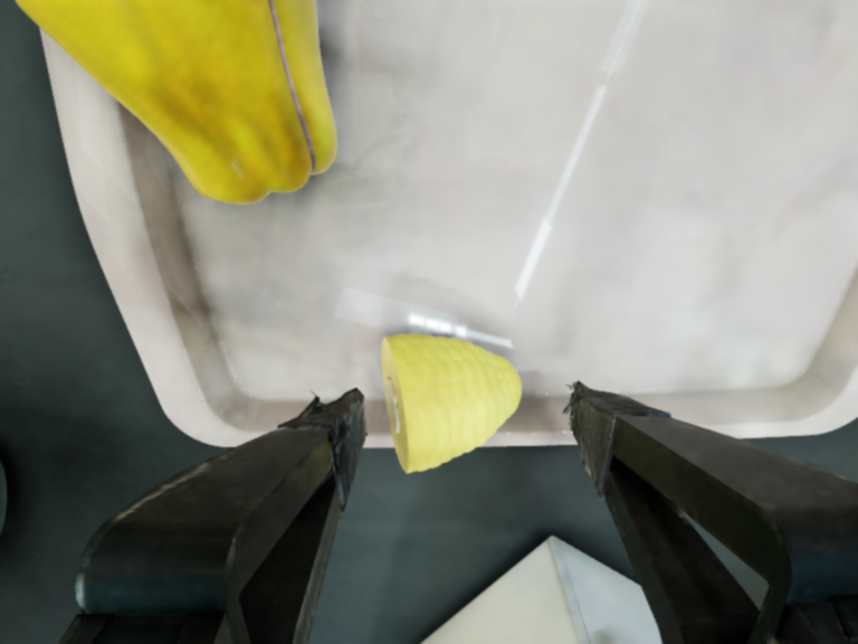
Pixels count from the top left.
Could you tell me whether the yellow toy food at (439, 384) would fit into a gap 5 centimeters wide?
yep
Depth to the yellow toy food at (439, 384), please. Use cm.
12.9 centimeters
